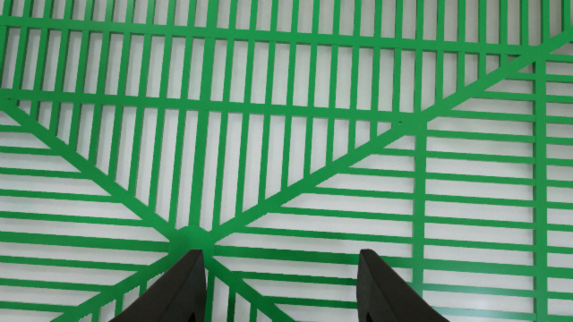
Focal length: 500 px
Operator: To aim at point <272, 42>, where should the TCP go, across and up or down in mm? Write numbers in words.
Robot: Three millimetres to the left; forty-two millimetres up.
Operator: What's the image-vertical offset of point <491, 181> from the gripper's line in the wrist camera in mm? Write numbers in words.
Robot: Twelve millimetres up.
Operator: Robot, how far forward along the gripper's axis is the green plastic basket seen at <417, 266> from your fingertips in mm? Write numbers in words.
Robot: Eight millimetres.
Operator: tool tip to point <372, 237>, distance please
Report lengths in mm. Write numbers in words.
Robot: Twenty-seven millimetres.
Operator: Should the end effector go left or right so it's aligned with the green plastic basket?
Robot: Right.
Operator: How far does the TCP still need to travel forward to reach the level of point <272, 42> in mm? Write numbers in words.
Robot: Forty-six millimetres.
